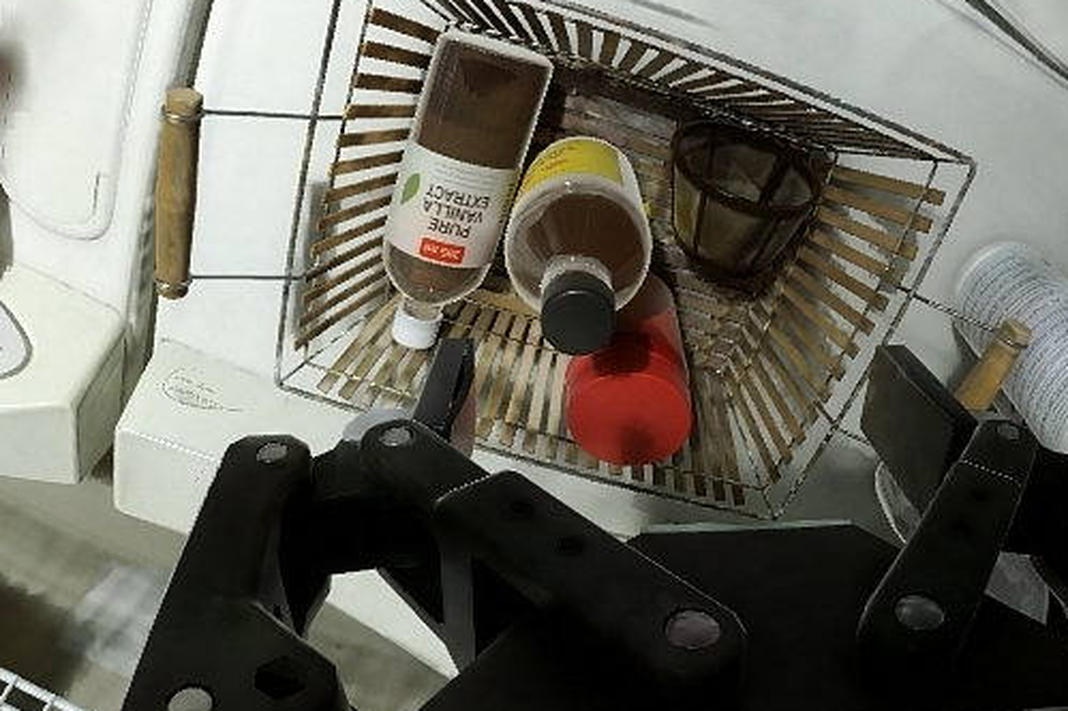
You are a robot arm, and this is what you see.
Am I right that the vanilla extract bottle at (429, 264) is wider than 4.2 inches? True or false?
False
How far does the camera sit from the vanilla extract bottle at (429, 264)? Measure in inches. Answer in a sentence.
The vanilla extract bottle at (429, 264) appears at a camera distance of 16.1 inches.
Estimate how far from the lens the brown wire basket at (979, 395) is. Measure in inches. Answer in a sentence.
The brown wire basket at (979, 395) has a depth from the camera of 14.1 inches.
